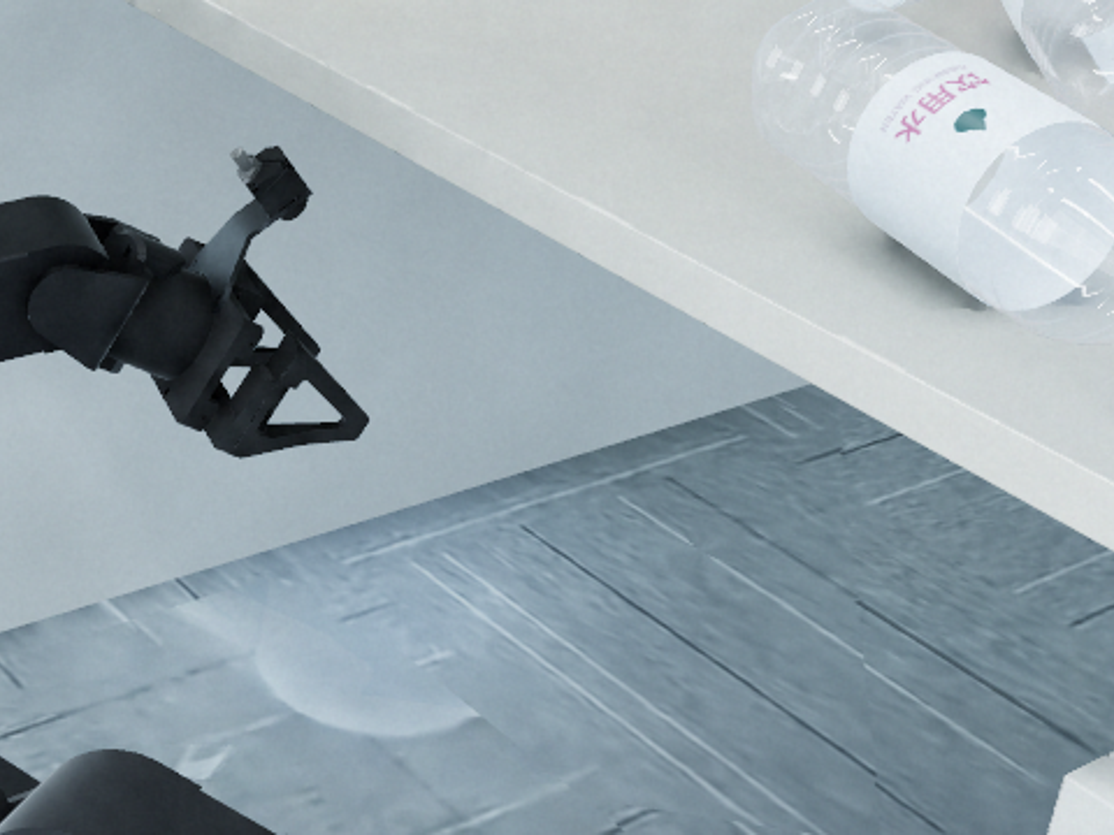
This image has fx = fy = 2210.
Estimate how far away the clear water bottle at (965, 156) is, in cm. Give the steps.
Real size ≈ 5.8 cm
Edge pixels: (907, 248), (1016, 78)
Size in the image = √((1016 - 907)² + (248 - 78)²) = 202 px
Distance from the camera = focal length × real size / size in the image = 2210 × 5.8 / 202 = 63.5 cm
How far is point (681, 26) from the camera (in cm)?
86.5
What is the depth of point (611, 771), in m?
1.68
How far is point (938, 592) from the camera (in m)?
1.96
